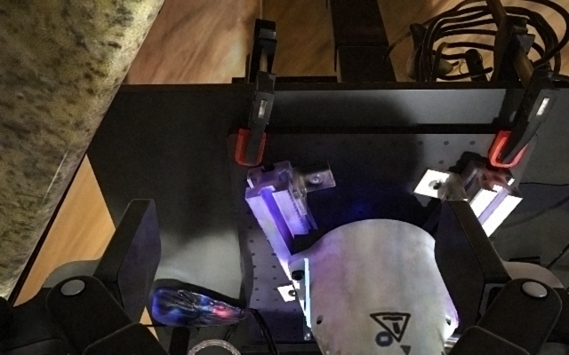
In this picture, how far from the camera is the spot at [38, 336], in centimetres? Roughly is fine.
Somewhere near 10 cm.
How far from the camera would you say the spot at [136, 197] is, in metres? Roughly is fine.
The camera is 0.57 m from the spot at [136, 197].
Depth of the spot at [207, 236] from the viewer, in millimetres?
That's 613 mm.
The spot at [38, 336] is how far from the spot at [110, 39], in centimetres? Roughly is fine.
~24 cm
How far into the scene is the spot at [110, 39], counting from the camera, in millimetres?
Close to 302 mm.
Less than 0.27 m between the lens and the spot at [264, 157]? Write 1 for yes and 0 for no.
0
